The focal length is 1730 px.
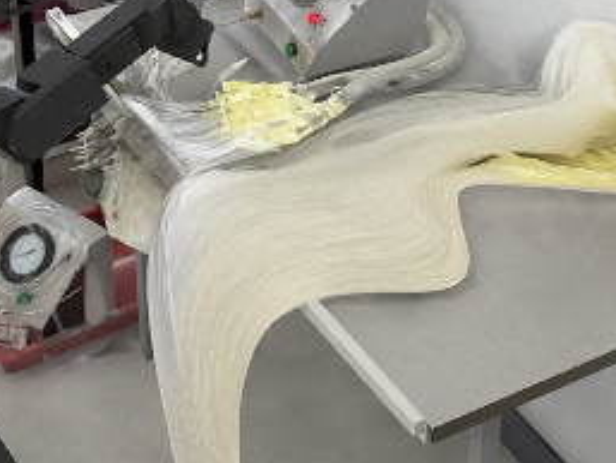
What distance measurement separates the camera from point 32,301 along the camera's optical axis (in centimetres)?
354.2

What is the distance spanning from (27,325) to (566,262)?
54.29 inches

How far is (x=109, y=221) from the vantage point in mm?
2785

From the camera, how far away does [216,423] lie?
98.89 inches

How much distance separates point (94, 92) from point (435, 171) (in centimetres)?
52.8

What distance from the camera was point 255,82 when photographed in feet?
9.577

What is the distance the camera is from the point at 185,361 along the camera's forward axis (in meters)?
2.570

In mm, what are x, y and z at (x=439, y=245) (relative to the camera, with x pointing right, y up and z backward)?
(192, -21, -2521)

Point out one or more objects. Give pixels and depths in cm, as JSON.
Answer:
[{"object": "gauge tester", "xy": [25, 241], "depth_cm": 359.9}]

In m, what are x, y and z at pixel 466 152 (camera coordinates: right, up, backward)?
(0.246, 0.123, -2.687)

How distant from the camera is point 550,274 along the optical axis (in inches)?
98.88

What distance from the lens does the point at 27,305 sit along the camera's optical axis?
139.48 inches

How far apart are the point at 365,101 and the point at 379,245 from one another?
0.426m

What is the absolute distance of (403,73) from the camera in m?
2.903

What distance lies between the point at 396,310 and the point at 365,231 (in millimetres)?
155
